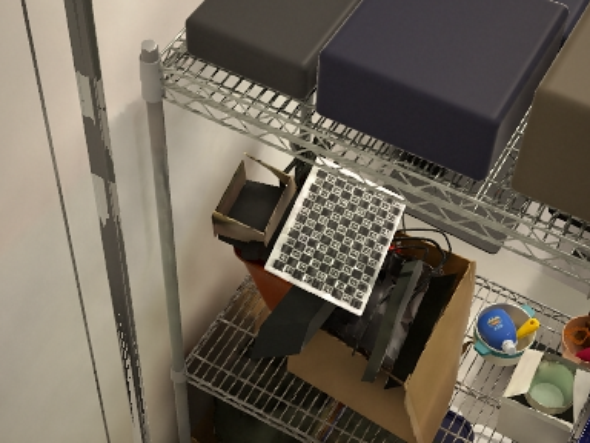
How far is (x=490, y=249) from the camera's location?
3.46 m

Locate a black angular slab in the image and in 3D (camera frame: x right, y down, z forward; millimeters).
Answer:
(275, 340), at (-35, 220, 2098)

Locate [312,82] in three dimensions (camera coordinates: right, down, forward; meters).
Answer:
(0.025, -0.196, 1.604)

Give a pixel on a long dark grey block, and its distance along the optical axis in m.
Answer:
[409, 285], 2.128 m

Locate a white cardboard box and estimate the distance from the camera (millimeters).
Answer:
(510, 419), 2186 millimeters

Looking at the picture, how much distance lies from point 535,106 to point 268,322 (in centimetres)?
84.2

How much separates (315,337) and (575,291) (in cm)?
144.2

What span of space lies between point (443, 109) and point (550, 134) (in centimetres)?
14.0

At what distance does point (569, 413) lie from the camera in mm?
2185

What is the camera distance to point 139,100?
5.930ft

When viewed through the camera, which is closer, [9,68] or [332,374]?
[9,68]

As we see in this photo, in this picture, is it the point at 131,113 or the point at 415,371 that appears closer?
the point at 131,113

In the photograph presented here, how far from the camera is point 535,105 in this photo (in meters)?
1.39

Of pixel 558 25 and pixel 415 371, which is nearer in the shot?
pixel 558 25

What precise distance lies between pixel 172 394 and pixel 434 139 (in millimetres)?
1235

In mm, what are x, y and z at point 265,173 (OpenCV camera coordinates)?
(-67, -108, 2540)

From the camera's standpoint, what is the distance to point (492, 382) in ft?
10.41

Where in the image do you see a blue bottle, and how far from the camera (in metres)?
[501,337], 2.299 metres

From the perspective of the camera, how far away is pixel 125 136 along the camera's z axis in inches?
71.28

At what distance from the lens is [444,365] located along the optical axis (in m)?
2.21

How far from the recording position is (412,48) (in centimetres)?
151.4
